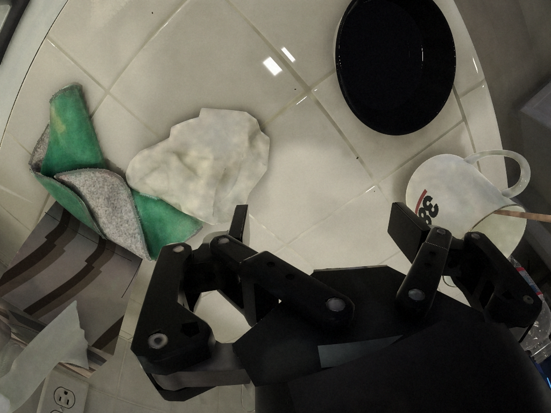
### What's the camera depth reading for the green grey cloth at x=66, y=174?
18.5 cm.

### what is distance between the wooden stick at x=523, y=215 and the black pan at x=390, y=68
13.4 cm.

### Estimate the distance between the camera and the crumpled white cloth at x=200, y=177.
21.2 cm.

